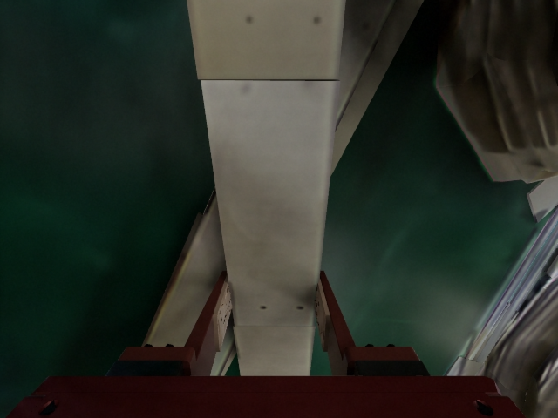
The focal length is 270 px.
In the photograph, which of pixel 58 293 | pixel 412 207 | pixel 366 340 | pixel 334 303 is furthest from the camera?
pixel 366 340

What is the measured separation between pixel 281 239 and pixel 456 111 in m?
0.251

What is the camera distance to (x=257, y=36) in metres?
0.092

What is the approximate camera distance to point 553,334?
14.96 inches

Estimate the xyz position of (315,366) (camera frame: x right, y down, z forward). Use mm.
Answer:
(41, 178, 306)

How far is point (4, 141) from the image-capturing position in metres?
0.172

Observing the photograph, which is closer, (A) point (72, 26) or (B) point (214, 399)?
(B) point (214, 399)

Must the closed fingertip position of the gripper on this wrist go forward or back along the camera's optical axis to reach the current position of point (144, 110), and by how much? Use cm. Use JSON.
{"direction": "forward", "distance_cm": 2.3}

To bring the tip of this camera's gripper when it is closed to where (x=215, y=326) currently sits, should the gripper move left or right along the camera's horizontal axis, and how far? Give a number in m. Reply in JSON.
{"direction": "left", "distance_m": 0.027}

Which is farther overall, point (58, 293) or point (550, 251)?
point (550, 251)

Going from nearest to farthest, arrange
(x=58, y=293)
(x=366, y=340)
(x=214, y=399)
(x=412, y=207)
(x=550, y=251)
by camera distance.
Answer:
(x=214, y=399)
(x=58, y=293)
(x=412, y=207)
(x=366, y=340)
(x=550, y=251)

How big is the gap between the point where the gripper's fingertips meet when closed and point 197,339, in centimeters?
6.4

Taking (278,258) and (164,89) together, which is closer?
(278,258)

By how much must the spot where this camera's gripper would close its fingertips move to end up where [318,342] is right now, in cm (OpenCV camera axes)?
(4.7, 9.8, 13.0)

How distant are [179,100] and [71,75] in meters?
0.065

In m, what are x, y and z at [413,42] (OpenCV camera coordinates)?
(0.121, -0.150, 0.244)

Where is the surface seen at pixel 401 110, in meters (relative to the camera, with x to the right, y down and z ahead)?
(0.116, -0.094, 0.257)

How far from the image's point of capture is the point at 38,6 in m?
0.161

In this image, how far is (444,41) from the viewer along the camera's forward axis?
9.74 inches

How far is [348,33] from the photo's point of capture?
0.162 metres

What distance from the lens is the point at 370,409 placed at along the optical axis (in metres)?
0.075

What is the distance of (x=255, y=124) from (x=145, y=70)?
5.08 inches

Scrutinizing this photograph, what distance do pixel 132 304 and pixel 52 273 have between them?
0.060m

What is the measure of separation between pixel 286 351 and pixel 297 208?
11.7 cm

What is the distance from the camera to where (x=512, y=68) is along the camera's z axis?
20.9 centimetres

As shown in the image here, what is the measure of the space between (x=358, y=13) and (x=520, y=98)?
170mm

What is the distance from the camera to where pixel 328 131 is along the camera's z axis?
0.109m
